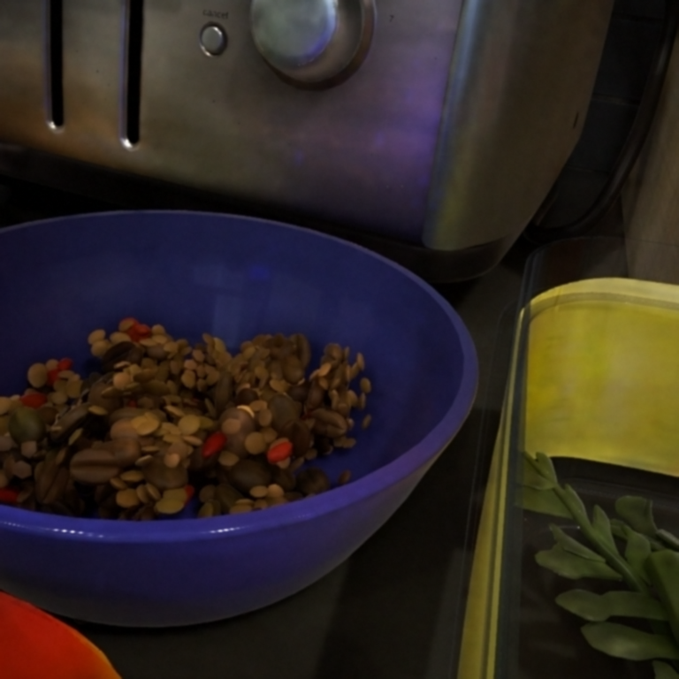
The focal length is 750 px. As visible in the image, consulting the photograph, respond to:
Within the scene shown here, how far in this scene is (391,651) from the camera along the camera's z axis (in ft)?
0.51

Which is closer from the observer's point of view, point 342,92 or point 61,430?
point 61,430

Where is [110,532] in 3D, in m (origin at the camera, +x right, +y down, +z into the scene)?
(-0.035, 0.029, 0.113)

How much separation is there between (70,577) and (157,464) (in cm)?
3.6

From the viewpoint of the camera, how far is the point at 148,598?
0.425 feet

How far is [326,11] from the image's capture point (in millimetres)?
215

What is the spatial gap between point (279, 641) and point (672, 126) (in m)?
0.27

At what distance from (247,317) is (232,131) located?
0.07 metres

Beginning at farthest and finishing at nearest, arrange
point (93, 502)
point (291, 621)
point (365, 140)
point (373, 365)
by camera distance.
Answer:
point (365, 140) → point (373, 365) → point (93, 502) → point (291, 621)

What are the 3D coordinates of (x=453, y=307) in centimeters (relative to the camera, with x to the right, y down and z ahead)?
(4.6, -1.3, 30.3)

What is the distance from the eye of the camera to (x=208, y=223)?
23.2cm

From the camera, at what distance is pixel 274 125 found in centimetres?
24.8

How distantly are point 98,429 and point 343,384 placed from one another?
65 mm

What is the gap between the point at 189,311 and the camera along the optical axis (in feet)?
0.78

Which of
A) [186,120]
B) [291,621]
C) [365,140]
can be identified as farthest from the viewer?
[186,120]

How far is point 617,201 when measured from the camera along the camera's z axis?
0.45 meters

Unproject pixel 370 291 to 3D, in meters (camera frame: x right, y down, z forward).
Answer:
(0.009, -0.014, 0.220)

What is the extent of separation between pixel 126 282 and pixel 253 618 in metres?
0.12

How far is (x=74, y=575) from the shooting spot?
12.3 centimetres

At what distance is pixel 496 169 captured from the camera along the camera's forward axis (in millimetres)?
236

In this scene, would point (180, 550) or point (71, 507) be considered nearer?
point (180, 550)

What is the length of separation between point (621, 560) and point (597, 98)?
404 mm

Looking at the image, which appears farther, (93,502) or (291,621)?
(93,502)
